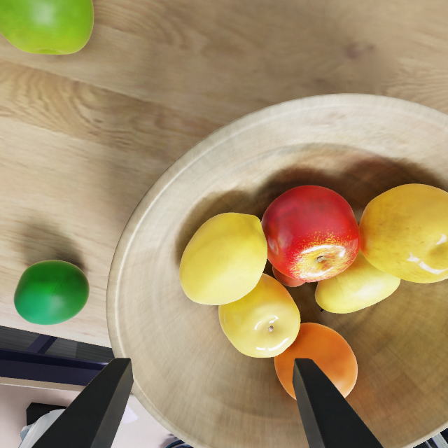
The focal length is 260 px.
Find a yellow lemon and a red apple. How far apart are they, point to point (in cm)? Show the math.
Yellow lemon: at (219, 260), depth ≈ 19.1 cm
Red apple: at (302, 234), depth ≈ 19.5 cm
Offset in the image plane ≈ 6.4 cm
Depth offset = 19.5 − 19.1 = 0.4 cm
Straight-line distance = √(offset in the image plane² + depth offset²) = √(6.4² + 0.4²) = 6.4 cm
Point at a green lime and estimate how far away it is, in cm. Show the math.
Pixel: (50, 283)
Edges: (51, 259), (51, 324)
Size in the image = 324 − 259 = 65 px
Real size ≈ 6.4 cm
Distance = focal length × real size ÷ size in the image = 260 × 6.4 ÷ 65 = 25.6 cm
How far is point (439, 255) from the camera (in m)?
0.18
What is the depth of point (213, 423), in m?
0.24
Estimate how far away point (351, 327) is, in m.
0.29
